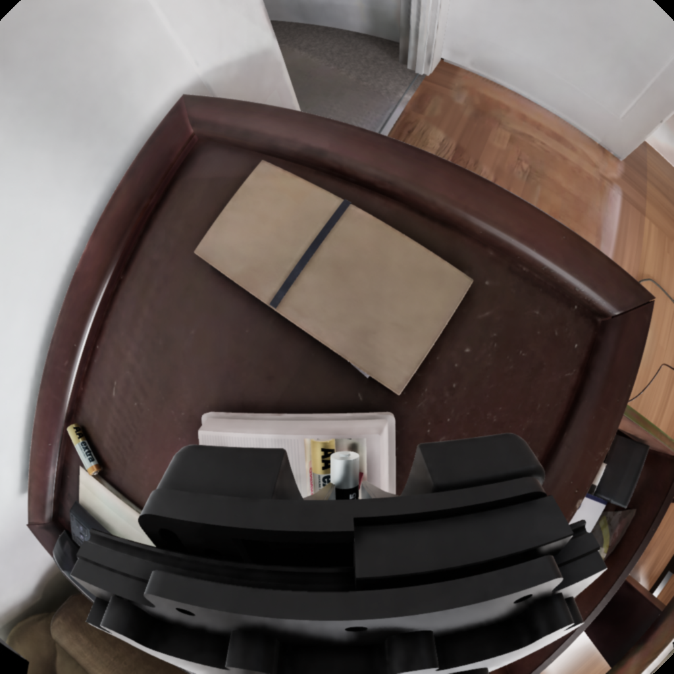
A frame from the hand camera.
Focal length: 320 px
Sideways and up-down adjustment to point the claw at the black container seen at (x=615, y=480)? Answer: 31.5 cm to the right, 11.8 cm down
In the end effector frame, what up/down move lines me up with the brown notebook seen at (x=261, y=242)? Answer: 10.8 cm up
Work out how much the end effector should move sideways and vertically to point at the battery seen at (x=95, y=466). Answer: 22.0 cm to the left, 6.1 cm down
